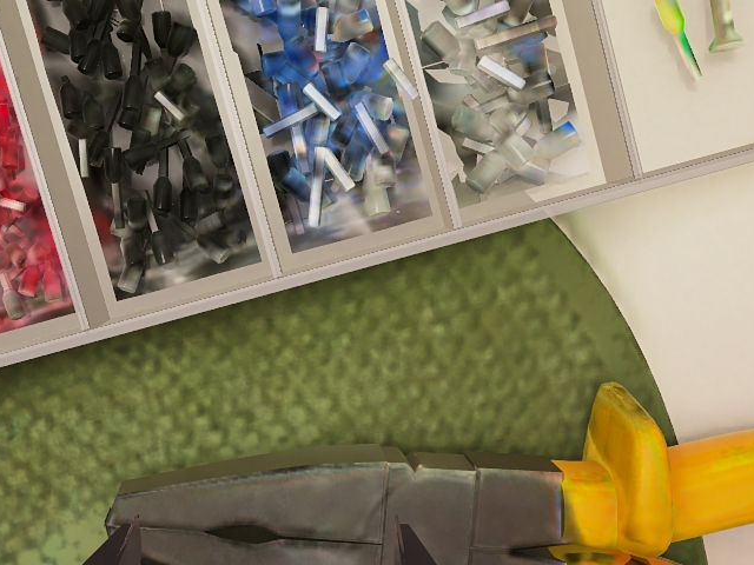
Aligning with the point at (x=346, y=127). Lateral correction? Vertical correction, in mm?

Lining the jaws up with the point at (x=346, y=127) requires a translation of 13 millimeters to the right and 38 millimeters up.

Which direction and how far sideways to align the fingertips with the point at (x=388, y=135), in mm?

The side offset from the fingertips to the point at (x=388, y=135) works out to 21 millimeters to the right.

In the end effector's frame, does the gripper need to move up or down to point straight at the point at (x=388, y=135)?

To aim directly at the point at (x=388, y=135), the end effector must shift, in its own frame, up.

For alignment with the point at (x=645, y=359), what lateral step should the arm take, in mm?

Seen from the wrist camera, the point at (x=645, y=359) is offset from the fingertips by 74 millimeters to the right.

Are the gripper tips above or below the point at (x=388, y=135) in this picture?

In the picture, the gripper tips are below the point at (x=388, y=135).

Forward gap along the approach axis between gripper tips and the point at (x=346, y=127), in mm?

Along where the gripper points, the separation between its tips and the point at (x=346, y=127) is 73 millimeters.

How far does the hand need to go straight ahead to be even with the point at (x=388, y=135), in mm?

Measured along the approach axis, the fingertips are short of the point at (x=388, y=135) by 72 millimeters.

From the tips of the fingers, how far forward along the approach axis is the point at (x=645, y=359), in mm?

Projected onto the approach axis, the distance from the fingertips to the point at (x=645, y=359) comes to 73 millimeters.

